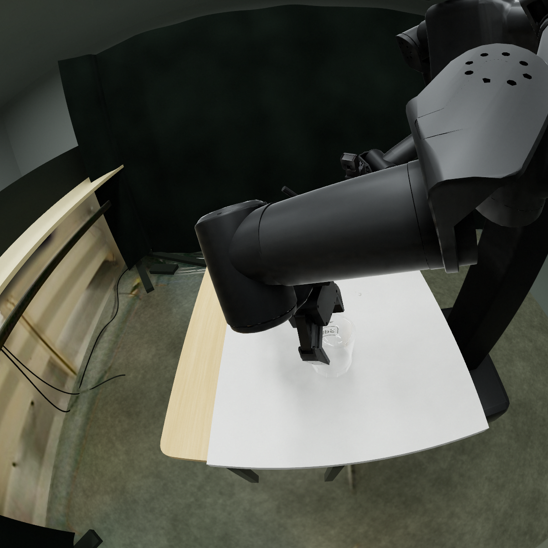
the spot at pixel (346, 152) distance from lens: 166 centimetres
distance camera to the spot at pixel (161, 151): 154 centimetres
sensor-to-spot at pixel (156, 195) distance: 177 centimetres
